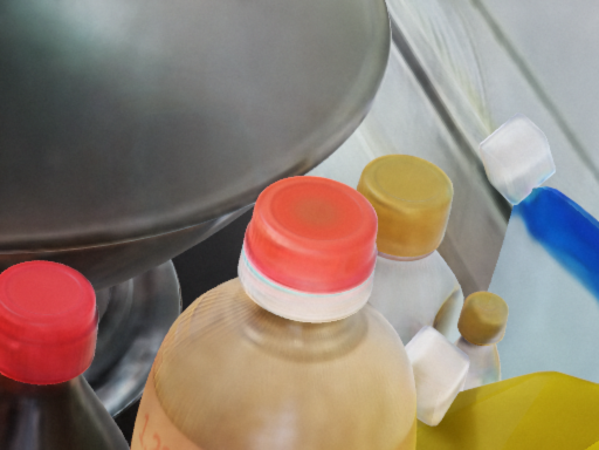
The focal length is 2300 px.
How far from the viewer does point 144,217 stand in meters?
0.750

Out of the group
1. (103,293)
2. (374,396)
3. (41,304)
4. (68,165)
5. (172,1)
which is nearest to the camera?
(374,396)

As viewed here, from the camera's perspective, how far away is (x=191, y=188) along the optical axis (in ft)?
2.502

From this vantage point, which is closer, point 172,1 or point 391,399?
point 391,399

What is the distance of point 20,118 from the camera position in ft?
2.465

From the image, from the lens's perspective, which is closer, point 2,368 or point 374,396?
point 374,396

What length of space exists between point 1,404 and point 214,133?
0.140m

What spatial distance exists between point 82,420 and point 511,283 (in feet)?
0.594

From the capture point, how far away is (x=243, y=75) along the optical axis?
2.623 feet

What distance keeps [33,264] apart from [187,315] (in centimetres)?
8.7

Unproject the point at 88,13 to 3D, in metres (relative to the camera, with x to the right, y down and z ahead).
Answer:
(-0.072, -0.072, 0.785)

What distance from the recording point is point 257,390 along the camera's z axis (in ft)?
1.926

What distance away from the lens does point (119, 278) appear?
2.645 ft

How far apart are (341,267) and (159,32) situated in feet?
0.782

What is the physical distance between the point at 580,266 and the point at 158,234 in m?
0.140

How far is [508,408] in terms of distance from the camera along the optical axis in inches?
25.91

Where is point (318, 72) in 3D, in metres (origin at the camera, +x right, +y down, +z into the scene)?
(0.007, -0.055, 0.823)

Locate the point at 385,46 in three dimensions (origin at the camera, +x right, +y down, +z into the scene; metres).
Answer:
(0.032, -0.067, 0.860)

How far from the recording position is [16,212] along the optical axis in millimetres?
735

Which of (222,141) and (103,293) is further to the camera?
(103,293)

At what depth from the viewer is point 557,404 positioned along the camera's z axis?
2.146 ft

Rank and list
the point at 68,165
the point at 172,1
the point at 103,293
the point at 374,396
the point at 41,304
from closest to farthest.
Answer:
the point at 374,396 → the point at 41,304 → the point at 68,165 → the point at 172,1 → the point at 103,293

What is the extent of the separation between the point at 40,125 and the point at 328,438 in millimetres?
207
